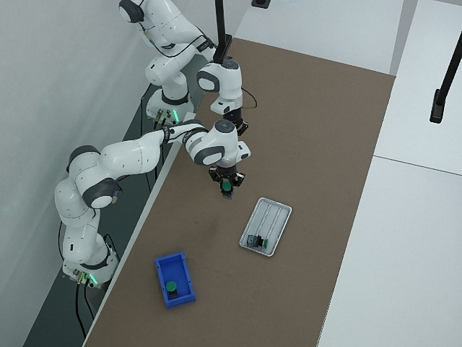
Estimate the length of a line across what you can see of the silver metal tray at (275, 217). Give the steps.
True size ≈ 14.2 cm
Edge pixels: (249, 219), (282, 233)
Size in the image = √((282 − 249)² + (233 − 219)²) = 36 px
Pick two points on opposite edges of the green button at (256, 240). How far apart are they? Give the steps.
True size ≈ 8.5 cm
Edge pixels: (246, 240), (268, 242)
Size in the image = √((268 − 246)² + (242 − 240)²) = 22 px
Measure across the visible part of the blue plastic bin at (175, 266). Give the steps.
True size ≈ 18.9 cm
Edge pixels: (168, 255), (181, 304)
Size in the image = √((181 − 168)² + (304 − 255)²) = 51 px
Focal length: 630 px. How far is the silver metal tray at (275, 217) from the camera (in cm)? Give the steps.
Distance from the camera = focal length × true size ÷ size in the image = 630 × 14.2 ÷ 36 = 248.5 cm
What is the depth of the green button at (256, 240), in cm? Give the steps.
Distance from the camera = focal length × true size ÷ size in the image = 630 × 8.5 ÷ 22 = 243.4 cm
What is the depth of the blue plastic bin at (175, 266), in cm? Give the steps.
Distance from the camera = focal length × true size ÷ size in the image = 630 × 18.9 ÷ 51 = 233.5 cm
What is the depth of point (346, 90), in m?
2.85
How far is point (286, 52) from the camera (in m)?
2.99
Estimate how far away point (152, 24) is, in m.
2.52
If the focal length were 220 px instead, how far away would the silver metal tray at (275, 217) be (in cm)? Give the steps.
Distance from the camera = focal length × true size ÷ size in the image = 220 × 14.2 ÷ 36 = 86.8 cm
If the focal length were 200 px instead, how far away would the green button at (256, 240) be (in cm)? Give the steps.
Distance from the camera = focal length × true size ÷ size in the image = 200 × 8.5 ÷ 22 = 77.3 cm
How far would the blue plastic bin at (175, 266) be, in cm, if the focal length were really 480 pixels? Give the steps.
Distance from the camera = focal length × true size ÷ size in the image = 480 × 18.9 ÷ 51 = 177.9 cm
